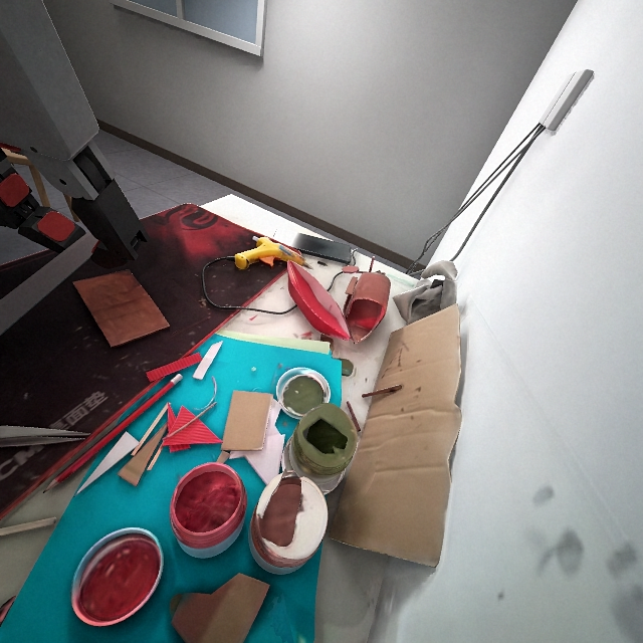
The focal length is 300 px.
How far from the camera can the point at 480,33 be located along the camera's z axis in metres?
1.409

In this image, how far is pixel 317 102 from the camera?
1.867 m

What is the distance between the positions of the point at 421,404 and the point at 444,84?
74.41 inches

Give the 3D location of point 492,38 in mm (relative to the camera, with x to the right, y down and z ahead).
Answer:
(804, -1328, 1402)

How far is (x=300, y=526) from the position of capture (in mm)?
241

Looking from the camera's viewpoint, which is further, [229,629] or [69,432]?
[69,432]

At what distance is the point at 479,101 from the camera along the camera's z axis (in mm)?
1543

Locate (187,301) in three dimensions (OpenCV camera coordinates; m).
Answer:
(-0.206, -0.030, 0.458)

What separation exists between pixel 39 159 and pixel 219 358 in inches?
10.39

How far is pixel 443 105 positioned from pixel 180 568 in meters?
2.084

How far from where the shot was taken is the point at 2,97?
0.218 metres

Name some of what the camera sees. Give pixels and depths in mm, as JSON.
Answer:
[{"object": "brown cardboard boat model", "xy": [364, 308], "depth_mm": 552}, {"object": "grey rag", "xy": [430, 296], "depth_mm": 522}, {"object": "small brown cardboard", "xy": [193, 613], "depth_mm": 226}, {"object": "leaning cardboard sheet", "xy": [396, 428], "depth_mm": 335}, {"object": "translucent ruler", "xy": [26, 295], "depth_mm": 330}, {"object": "brown paint jar", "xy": [301, 510], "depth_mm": 250}]

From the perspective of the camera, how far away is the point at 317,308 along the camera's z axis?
51.6cm

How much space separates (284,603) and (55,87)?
1.446ft

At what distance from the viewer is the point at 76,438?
0.964 ft

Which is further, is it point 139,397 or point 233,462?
point 139,397

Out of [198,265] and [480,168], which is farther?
[480,168]

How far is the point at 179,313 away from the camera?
43.8cm
